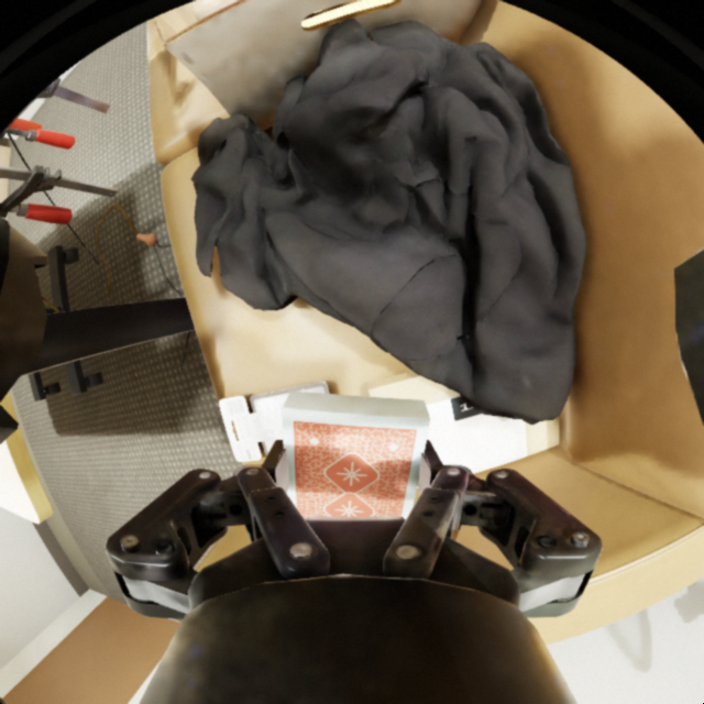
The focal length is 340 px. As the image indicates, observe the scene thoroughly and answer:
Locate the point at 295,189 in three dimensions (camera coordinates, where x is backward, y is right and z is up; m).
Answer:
(-0.297, -0.054, 0.154)

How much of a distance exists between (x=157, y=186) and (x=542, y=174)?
114.4 cm

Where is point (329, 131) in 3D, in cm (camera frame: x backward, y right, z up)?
(-24.3, -1.9, 18.3)

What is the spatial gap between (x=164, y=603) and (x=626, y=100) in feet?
1.193

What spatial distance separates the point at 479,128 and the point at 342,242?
0.507 feet

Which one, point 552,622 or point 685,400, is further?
point 552,622

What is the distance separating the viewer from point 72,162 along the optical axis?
3.227 feet

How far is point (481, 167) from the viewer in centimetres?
22.9

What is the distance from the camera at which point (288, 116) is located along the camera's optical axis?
0.242m

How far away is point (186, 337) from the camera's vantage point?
1.006 m

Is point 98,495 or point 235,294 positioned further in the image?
point 98,495

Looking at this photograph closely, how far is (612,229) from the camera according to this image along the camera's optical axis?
0.211 metres

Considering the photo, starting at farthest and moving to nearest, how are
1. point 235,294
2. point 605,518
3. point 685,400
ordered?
point 235,294
point 605,518
point 685,400

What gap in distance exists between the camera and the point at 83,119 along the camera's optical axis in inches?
36.89

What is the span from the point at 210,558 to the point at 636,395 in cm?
52.8

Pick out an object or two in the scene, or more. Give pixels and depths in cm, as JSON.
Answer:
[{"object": "dark cloth", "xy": [447, 252], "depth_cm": 29.2}]

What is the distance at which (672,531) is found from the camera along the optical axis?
7.10 inches

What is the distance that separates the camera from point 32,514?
0.231m
